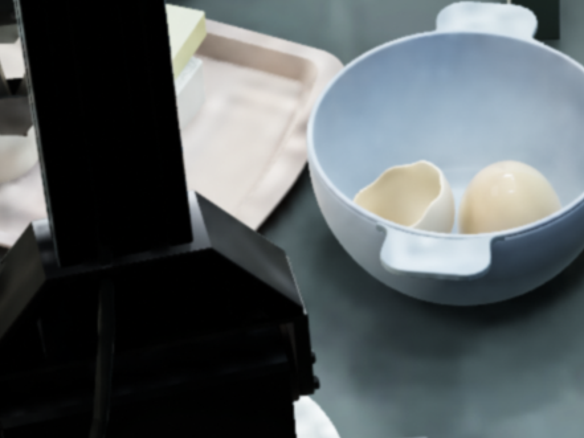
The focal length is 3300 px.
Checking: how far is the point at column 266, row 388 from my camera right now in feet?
Depth: 3.3 feet.
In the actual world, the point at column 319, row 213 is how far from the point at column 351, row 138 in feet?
It's about 0.1 feet.
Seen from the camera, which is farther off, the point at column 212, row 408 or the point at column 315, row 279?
That's the point at column 315, row 279.
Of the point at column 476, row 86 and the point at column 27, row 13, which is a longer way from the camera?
The farther one is the point at column 476, row 86.
